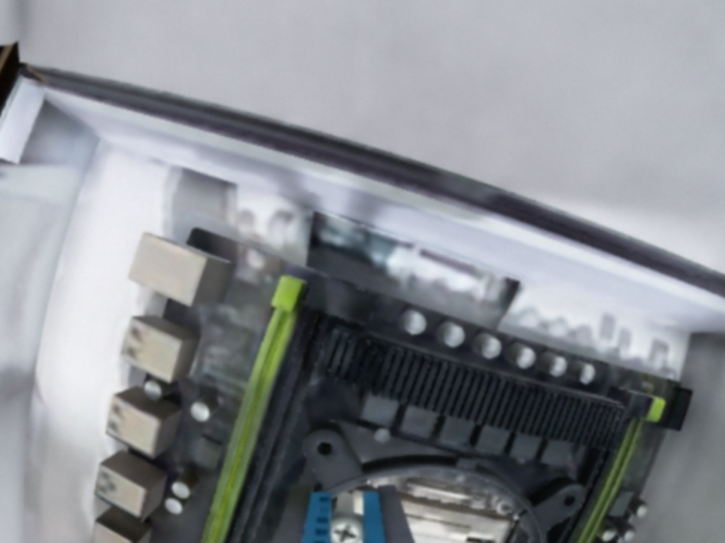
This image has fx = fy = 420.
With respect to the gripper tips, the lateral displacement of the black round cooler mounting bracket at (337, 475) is 0.002 m left.
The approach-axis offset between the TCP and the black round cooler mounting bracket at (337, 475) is 0.030 m.
